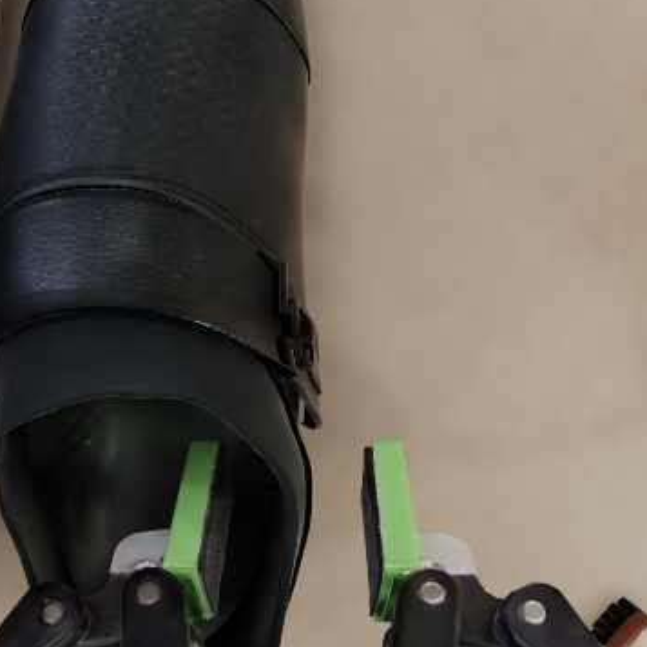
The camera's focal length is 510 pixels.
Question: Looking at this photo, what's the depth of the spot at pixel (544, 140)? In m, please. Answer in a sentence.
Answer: From where the picture was taken, the spot at pixel (544, 140) is about 0.200 meters away.

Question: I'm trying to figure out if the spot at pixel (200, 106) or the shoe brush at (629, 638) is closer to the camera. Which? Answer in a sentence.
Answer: Between the spot at pixel (200, 106) and the shoe brush at (629, 638), the lens is nearest to the spot at pixel (200, 106).

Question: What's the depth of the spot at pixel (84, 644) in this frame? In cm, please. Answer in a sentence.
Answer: The range from the camera to the spot at pixel (84, 644) is 7.2 centimeters.

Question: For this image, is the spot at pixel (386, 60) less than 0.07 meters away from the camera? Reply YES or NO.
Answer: NO

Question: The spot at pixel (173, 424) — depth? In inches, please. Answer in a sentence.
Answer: The spot at pixel (173, 424) sits 5.8 inches from the camera.

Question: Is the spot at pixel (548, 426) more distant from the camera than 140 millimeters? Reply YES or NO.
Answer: YES

